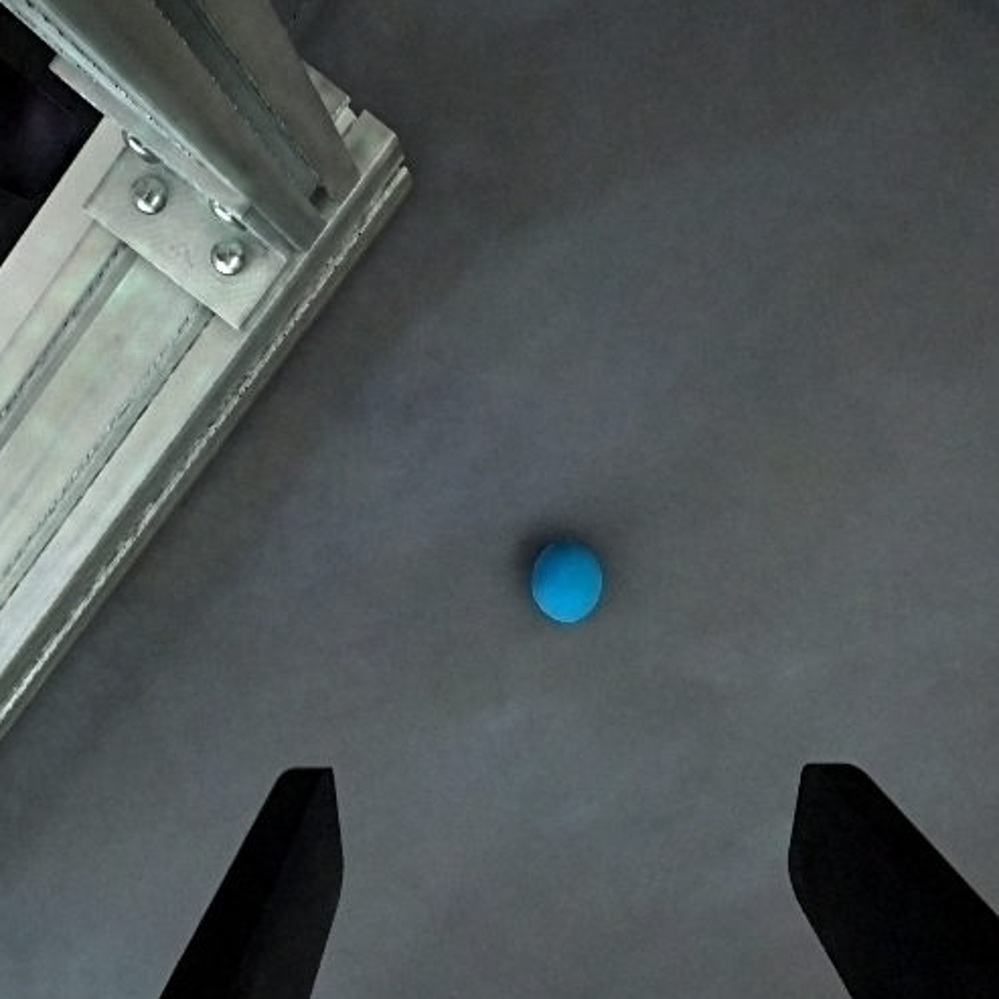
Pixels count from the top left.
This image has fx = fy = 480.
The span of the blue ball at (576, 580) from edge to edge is 3.2 centimeters.
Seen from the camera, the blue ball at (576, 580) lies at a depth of 21.0 centimeters.
